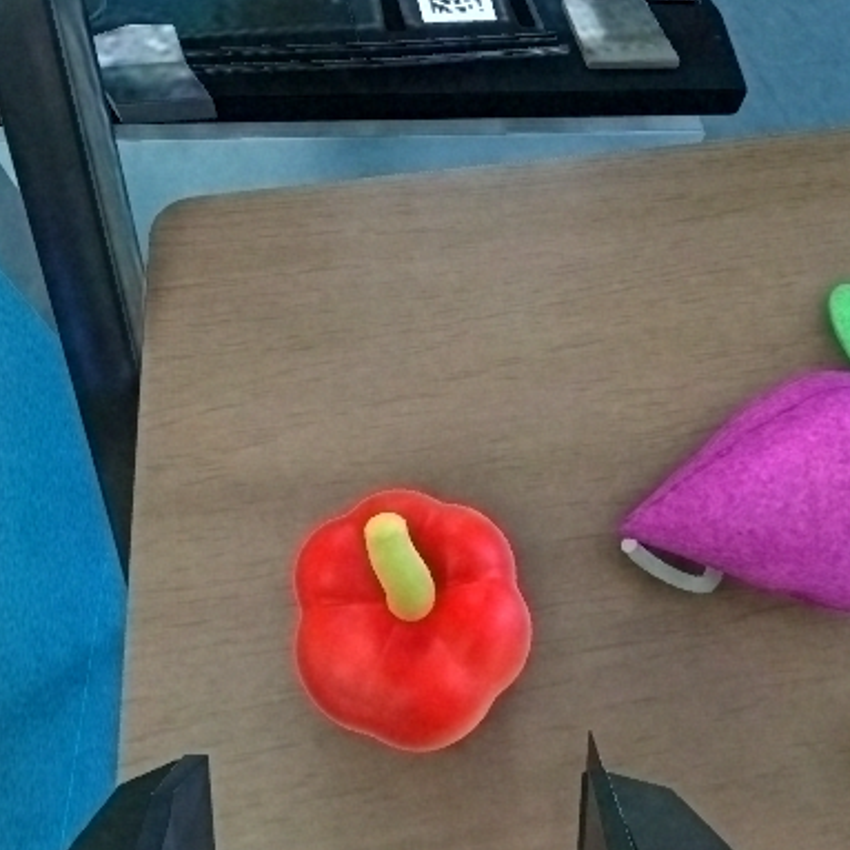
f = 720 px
<question>Quick check: the red bell pepper toy located at [411, 560] wider than 80 millimetres?</question>
<answer>No</answer>
<question>Please estimate how far the purple plush turnip located at [800, 493] lies from the red bell pepper toy located at [411, 560]. Answer in millimeters. Leave out the unit.</question>
<answer>91</answer>
<question>Which is nearer to the camera, would you say: the purple plush turnip located at [800, 493] or the red bell pepper toy located at [411, 560]?</question>
<answer>red bell pepper toy</answer>
